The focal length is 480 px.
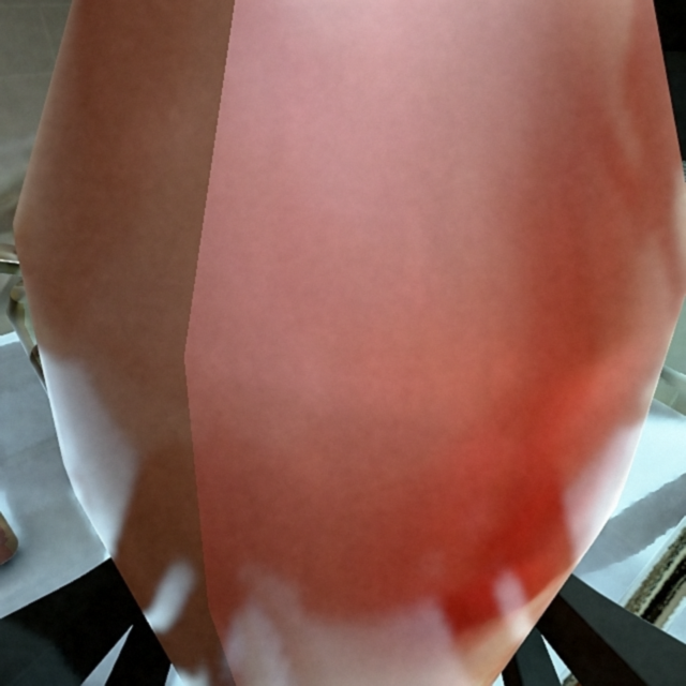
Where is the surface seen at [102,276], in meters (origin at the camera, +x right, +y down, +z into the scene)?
(-0.014, -0.004, 0.028)

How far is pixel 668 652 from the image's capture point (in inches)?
2.40

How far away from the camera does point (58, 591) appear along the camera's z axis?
71 mm

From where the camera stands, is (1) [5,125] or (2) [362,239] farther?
(1) [5,125]

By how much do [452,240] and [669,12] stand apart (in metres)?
0.16

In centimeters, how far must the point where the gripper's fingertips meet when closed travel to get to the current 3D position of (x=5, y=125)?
25.4

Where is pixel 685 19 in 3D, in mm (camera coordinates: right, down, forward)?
(90, -85, 126)

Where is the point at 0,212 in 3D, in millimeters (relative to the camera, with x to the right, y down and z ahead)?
(-179, -68, 251)

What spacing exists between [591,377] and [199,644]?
4.2 cm

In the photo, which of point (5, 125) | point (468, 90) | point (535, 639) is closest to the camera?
point (468, 90)

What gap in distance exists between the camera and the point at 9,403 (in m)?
0.28

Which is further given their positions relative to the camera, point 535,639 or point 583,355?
point 535,639

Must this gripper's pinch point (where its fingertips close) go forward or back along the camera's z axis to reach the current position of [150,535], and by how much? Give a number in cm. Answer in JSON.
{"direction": "back", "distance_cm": 7.5}

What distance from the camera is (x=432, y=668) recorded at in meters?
0.04

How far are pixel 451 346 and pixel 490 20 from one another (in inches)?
0.62

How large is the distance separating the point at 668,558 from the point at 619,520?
3.13 inches

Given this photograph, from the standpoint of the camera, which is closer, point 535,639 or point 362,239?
point 362,239

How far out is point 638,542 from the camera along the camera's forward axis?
28.1 centimetres

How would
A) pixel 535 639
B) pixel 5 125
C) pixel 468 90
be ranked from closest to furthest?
1. pixel 468 90
2. pixel 535 639
3. pixel 5 125

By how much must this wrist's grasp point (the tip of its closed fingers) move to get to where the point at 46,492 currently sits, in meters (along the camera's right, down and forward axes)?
(-0.171, 0.042, 0.168)

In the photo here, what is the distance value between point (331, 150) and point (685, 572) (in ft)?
0.86

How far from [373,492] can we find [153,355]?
15 millimetres

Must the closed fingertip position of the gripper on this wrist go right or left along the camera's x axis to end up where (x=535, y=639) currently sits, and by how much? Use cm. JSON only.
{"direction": "right", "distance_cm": 3.8}

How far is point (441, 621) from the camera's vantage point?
0.121 feet

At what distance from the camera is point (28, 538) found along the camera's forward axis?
0.26 metres

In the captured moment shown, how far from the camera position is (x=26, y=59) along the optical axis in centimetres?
22.7

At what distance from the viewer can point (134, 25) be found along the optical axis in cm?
2.6
